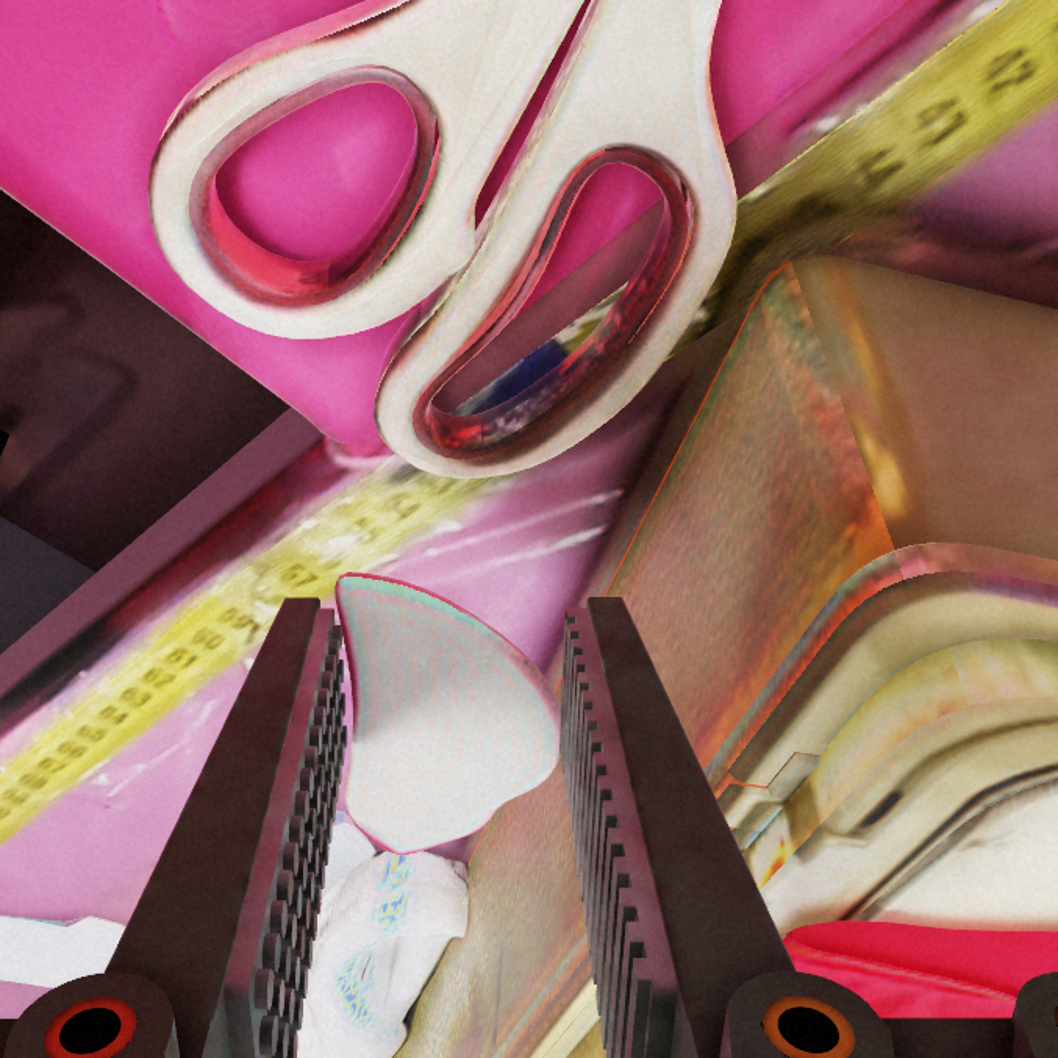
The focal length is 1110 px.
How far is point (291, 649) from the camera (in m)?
0.13
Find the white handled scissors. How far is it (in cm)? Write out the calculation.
Location: (600, 114)
Edges: (156, 239), (732, 239)
Apparent span = 732 - 156 = 576 px
Physical span ~ 8.4 cm
Distance = focal length * physical span / apparent span = 1110 * 8.4 / 576 = 16.2 cm
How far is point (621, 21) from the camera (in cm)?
13.9
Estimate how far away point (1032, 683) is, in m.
0.13
